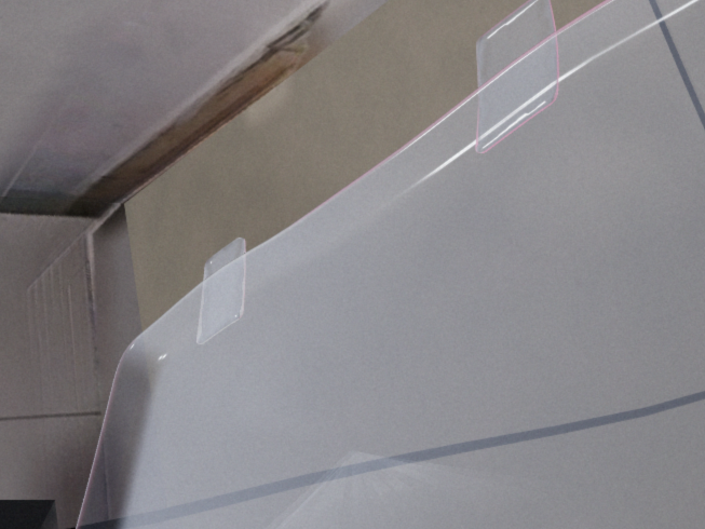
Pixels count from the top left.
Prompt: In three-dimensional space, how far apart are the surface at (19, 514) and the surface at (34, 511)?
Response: 0.1 centimeters

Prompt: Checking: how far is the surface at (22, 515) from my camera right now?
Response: 9.4 centimeters

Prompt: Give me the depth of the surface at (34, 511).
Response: 9.4 centimeters

